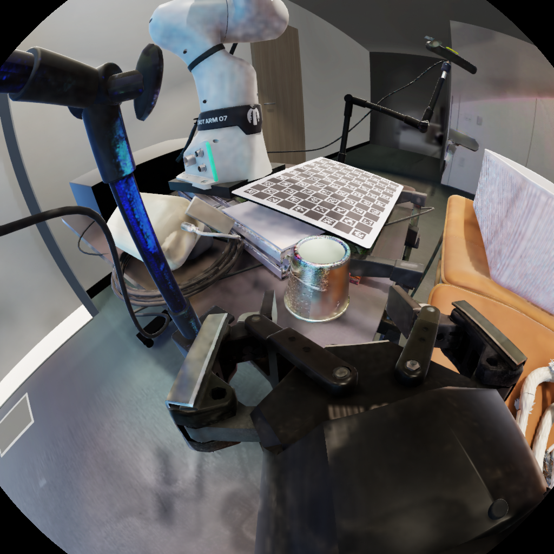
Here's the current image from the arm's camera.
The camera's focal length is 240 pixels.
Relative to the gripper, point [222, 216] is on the left.
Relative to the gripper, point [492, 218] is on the right.
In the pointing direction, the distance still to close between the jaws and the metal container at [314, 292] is 5 centimeters.
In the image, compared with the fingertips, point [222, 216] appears higher.
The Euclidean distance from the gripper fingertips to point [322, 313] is 7 centimeters.
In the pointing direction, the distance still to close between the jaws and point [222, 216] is 13 centimeters.
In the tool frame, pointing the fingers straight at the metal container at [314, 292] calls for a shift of 1 centimeter to the left and 2 centimeters down.
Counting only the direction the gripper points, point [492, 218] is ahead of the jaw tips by 17 centimeters.
